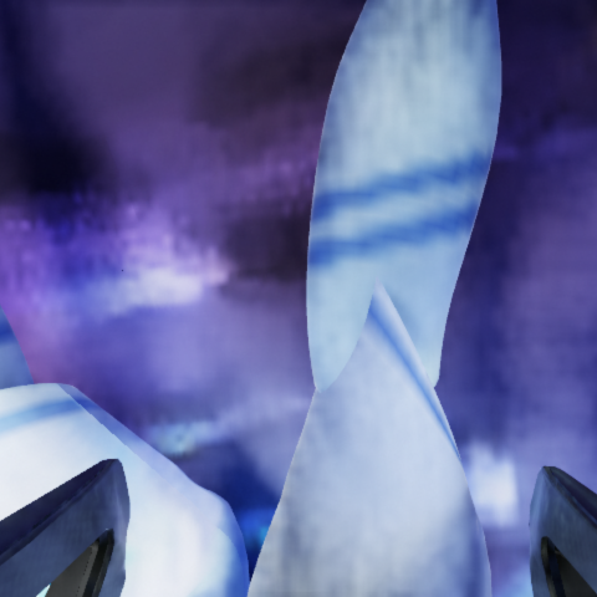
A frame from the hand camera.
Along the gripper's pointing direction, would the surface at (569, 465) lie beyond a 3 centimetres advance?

yes

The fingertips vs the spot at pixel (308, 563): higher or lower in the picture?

higher

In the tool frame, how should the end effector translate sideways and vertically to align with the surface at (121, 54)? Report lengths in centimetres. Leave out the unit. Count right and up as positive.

-8.1, 7.7

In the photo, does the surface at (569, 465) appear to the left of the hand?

no

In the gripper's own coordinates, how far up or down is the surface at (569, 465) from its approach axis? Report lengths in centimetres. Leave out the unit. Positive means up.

-4.7

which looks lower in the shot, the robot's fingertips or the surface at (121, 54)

the robot's fingertips

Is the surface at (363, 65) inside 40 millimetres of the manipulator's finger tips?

no

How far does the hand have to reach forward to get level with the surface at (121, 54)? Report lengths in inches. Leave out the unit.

5.7

